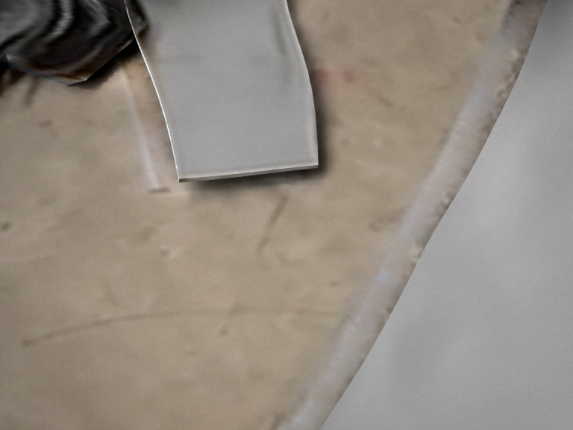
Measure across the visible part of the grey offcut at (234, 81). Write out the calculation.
Physical span ~ 10.1 cm
Opposite edges: (155, 91), (308, 73)
Apparent span = sqrt((308 - 155)**2 + (91 - 73)**2) = 154 px
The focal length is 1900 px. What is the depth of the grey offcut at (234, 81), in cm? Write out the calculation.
Depth = focal length * physical span / apparent span = 1900 * 10.1 / 154 = 124.6 cm
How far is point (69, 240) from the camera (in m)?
1.199
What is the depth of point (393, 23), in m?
1.294
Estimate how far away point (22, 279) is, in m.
1.183
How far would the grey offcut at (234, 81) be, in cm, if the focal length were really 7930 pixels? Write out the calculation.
Depth = focal length * physical span / apparent span = 7930 * 10.1 / 154 = 520.1 cm
